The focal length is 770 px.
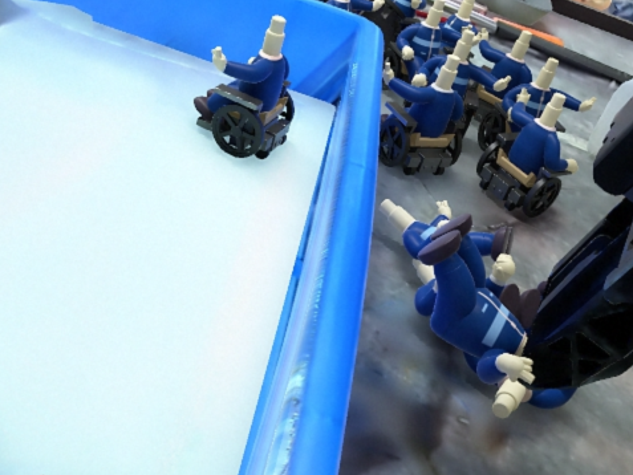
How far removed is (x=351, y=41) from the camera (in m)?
0.421

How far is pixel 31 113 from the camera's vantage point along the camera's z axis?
1.122 ft

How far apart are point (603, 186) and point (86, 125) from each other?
9.52 inches

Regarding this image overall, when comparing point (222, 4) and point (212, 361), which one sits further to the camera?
point (222, 4)

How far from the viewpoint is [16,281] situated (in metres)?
0.255

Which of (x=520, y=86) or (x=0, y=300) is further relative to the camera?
(x=520, y=86)

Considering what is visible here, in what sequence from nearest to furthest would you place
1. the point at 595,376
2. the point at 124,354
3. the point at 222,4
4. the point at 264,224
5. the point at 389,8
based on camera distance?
the point at 595,376
the point at 124,354
the point at 264,224
the point at 222,4
the point at 389,8

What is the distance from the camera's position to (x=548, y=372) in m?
0.226

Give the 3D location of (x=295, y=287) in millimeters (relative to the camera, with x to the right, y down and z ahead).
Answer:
(-8, 19, 299)

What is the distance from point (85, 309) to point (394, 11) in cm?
33.5

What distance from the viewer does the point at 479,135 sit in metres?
0.472

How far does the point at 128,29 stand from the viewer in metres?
0.445

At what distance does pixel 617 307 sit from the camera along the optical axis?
7.56 inches

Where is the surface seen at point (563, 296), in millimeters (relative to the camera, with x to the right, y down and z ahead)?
(68, 16, 207)

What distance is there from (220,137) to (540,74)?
0.200 metres

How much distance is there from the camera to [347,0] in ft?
1.540

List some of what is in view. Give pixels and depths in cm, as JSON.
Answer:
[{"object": "blue figurine", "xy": [458, 264], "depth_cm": 22.7}]
